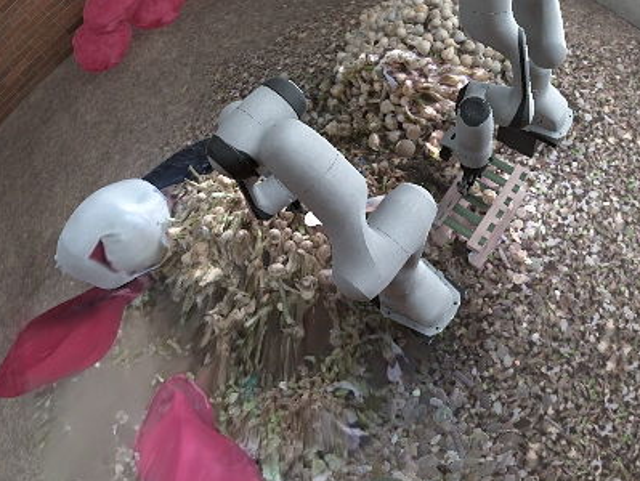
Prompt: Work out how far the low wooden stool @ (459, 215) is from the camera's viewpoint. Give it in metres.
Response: About 1.16 meters

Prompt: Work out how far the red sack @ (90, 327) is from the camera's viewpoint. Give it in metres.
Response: About 1.51 meters

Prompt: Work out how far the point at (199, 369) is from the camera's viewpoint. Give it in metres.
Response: About 1.33 meters

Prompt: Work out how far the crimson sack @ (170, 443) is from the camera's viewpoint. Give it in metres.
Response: About 1.19 meters

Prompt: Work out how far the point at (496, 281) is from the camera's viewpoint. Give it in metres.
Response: About 1.17 meters

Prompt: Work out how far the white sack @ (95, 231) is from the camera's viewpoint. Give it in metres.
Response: About 1.34 meters

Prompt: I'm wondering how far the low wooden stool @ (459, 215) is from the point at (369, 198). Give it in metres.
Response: About 0.33 meters

